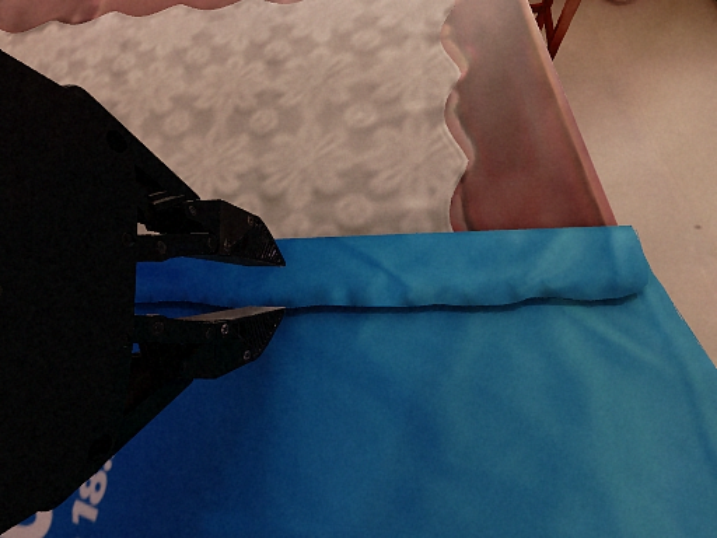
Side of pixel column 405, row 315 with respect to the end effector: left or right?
right

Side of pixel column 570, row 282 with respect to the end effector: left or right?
right

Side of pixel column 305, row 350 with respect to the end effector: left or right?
right

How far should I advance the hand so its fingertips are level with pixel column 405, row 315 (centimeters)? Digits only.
1.6

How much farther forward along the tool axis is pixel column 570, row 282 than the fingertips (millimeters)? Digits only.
19

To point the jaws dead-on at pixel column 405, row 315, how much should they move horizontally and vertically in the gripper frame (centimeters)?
right by 9.3; down by 2.0

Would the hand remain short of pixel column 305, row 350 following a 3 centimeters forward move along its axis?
no

